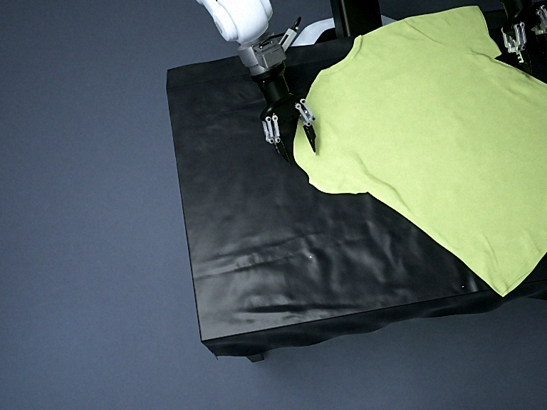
- distance camera the spot at (440, 107)
[centimeters] Answer in JSON.
- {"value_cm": 102.3}
- distance camera the spot at (242, 30)
[centimeters] Answer in JSON.
- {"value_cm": 79.2}
- distance camera the spot at (382, 188)
[centimeters] Answer in JSON.
- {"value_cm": 94.5}
- distance camera the spot at (272, 133)
[centimeters] Answer in JSON.
- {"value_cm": 89.5}
- distance camera the spot at (295, 261)
[centimeters] Answer in JSON.
- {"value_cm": 90.4}
